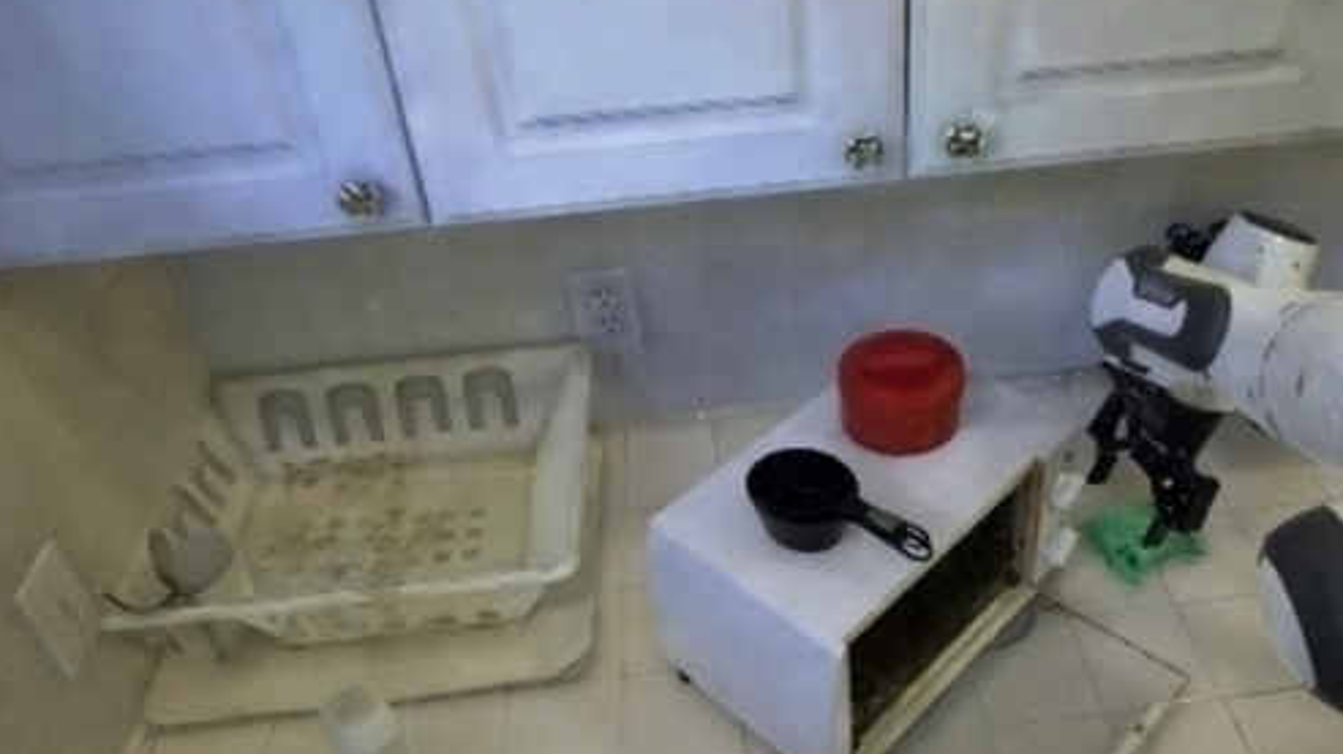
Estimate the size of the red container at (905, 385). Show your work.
Actual span ~ 11.4 cm
Opposite edges: (839, 393), (964, 393)
Span in the image = 964 - 839 = 125 px
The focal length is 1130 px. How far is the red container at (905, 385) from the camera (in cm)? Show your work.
Depth = focal length * actual span / span in the image = 1130 * 11.4 / 125 = 103.1 cm
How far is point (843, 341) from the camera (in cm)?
138.9
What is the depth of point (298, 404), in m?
1.358
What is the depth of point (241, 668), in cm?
114.2
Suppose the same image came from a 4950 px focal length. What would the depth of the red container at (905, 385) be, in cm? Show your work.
Depth = focal length * actual span / span in the image = 4950 * 11.4 / 125 = 451.4 cm
